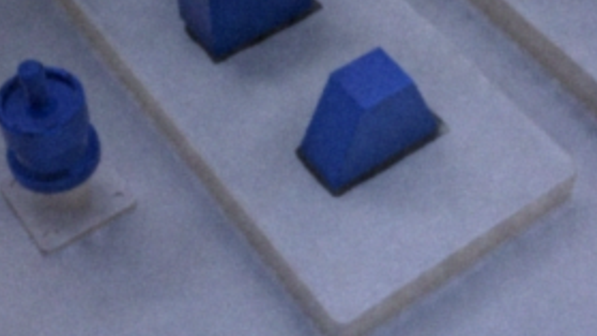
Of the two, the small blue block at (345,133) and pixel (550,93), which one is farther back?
pixel (550,93)
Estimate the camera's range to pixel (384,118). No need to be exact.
17 centimeters
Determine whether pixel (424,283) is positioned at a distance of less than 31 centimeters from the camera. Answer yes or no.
yes
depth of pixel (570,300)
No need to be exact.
18 centimeters
